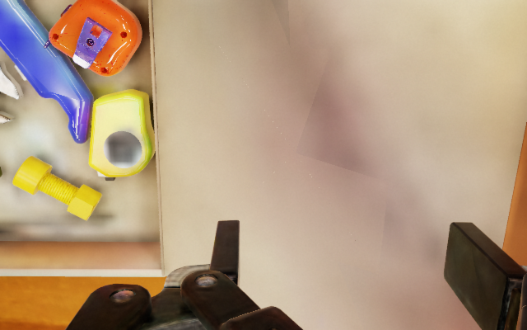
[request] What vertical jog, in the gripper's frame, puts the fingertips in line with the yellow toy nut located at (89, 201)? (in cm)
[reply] down by 6.9 centimeters
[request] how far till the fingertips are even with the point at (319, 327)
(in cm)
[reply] 11.2 centimeters
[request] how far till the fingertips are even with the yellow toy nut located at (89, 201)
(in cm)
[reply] 22.4 centimeters
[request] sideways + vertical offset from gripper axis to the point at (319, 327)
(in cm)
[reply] right by 1.3 centimeters; down by 11.4 centimeters
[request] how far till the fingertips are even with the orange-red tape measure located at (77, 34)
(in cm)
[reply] 21.1 centimeters
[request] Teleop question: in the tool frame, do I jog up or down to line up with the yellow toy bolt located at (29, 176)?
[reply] down
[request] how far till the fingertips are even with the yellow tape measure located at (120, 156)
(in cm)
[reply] 22.0 centimeters
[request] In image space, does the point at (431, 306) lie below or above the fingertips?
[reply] below
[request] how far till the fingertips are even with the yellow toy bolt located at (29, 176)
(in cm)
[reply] 21.9 centimeters
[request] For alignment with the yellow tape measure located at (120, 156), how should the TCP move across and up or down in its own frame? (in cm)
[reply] left by 13.5 centimeters; down by 2.9 centimeters
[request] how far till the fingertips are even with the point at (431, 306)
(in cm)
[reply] 7.2 centimeters
